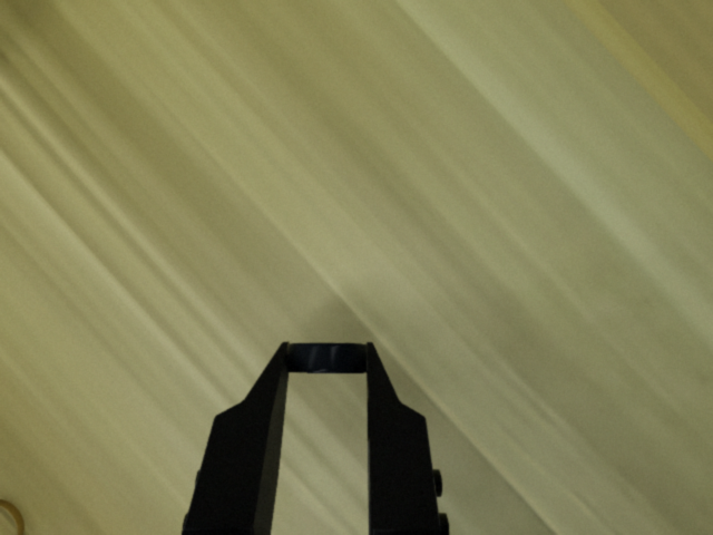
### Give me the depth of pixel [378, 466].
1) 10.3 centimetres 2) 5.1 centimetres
1

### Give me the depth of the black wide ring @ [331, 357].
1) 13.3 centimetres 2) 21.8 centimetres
1

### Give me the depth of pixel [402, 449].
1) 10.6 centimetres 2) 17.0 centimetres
1

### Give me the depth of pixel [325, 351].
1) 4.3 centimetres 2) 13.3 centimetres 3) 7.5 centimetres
2

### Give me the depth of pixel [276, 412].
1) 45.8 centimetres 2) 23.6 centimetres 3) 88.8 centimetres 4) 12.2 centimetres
4

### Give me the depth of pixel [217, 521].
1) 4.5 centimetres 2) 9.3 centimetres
2

